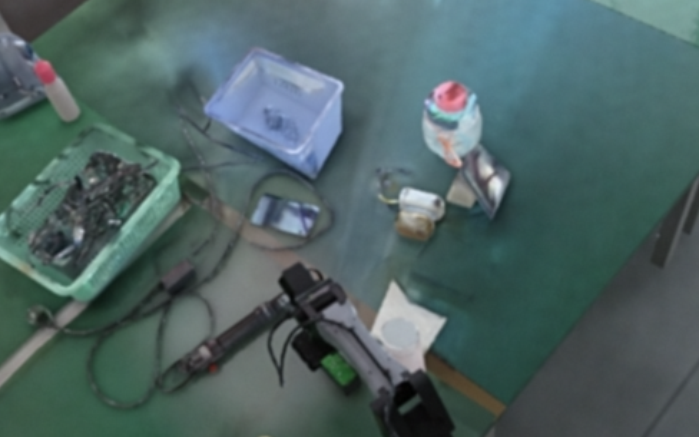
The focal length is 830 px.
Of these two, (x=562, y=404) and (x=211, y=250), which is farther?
(x=562, y=404)

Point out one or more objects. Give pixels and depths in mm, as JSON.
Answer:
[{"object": "grey backpack", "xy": [6, 58], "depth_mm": 2026}, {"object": "phone", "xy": [290, 224], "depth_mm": 1836}, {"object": "blue plastic basket", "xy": [268, 102], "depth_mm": 2059}]

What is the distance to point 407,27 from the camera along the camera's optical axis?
2.15 meters

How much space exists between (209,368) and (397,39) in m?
0.97

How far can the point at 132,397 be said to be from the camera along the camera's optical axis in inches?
65.35

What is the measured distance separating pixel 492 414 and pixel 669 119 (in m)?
0.80

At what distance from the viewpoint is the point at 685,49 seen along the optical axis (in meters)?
1.98

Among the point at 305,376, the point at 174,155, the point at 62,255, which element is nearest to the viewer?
the point at 305,376

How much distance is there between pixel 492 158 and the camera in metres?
1.85

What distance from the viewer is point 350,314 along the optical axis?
4.187ft

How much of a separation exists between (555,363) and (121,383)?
127.0cm

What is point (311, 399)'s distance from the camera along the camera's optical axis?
161.0cm

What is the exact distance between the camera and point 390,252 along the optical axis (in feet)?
5.82

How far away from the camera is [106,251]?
68.97 inches

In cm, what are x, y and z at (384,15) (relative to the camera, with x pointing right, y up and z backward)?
(9.0, 52.9, -218.3)

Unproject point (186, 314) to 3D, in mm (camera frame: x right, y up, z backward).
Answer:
(-344, -203, -1752)

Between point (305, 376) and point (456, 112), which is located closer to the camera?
point (305, 376)

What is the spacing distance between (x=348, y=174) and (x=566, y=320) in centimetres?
58.5
